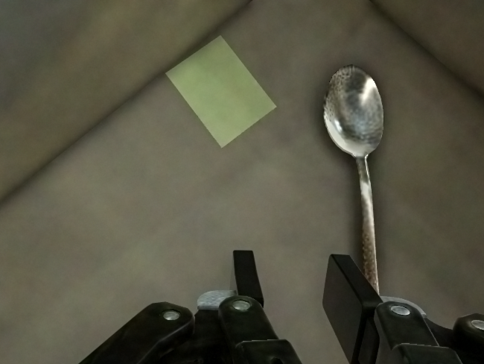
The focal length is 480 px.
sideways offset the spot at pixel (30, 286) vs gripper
110 millimetres to the left
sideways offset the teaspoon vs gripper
47 millimetres to the right
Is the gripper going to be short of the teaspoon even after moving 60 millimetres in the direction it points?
Yes
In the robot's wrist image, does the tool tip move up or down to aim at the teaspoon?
Up
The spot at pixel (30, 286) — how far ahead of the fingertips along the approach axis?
44 millimetres
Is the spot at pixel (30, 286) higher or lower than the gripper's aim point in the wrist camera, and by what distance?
27 millimetres down
